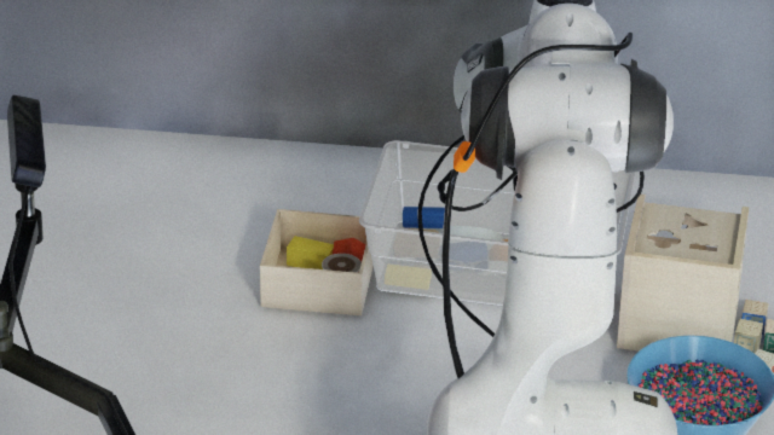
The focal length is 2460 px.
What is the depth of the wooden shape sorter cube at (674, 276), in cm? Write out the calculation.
Real span ~ 14.2 cm
Endpoints: (623, 270), (739, 284)
Apparent span = sqrt((739 - 623)**2 + (284 - 270)**2) = 117 px
Distance from the camera = focal length * real span / apparent span = 2460 * 14.2 / 117 = 298.6 cm
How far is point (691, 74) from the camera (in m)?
3.327
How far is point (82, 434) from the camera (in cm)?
290.9
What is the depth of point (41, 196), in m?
3.328
